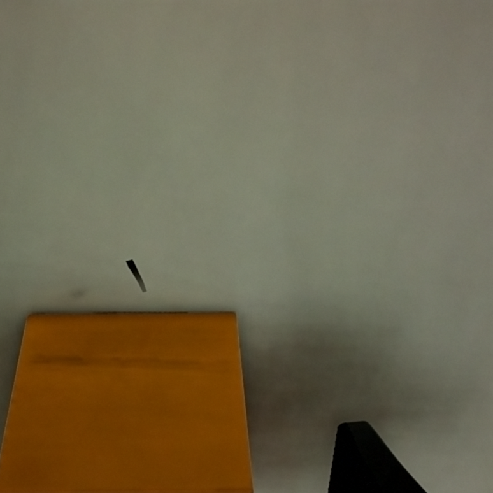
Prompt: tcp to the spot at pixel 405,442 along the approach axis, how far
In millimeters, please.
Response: 19 mm

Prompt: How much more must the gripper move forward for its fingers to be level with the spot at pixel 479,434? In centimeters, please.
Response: 1.8 cm

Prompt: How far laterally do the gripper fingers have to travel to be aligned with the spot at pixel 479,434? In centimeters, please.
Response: Right: 7.5 cm

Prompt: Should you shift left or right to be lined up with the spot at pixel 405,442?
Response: Right

